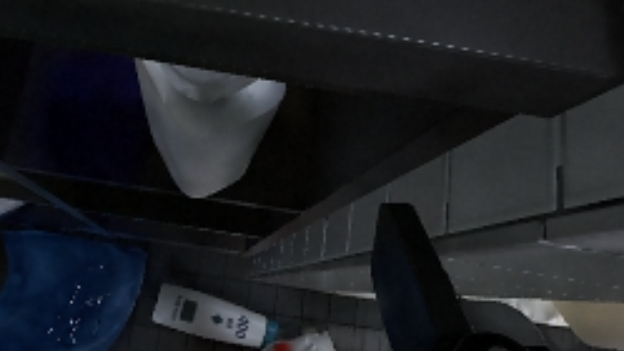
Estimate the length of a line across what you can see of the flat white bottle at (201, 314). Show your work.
Real size ≈ 21.8 cm
Endpoints: (158, 300), (275, 339)
Apparent size = √((275 - 158)² + (339 - 300)²) = 123 px
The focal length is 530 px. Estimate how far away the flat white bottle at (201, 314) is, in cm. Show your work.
Distance from the camera = focal length × real size / apparent size = 530 × 21.8 / 123 = 93.9 cm
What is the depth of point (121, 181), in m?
0.412
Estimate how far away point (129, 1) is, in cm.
13.1
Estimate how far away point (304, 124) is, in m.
0.436
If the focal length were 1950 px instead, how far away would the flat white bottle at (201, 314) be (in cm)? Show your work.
Distance from the camera = focal length × real size / apparent size = 1950 × 21.8 / 123 = 345.6 cm
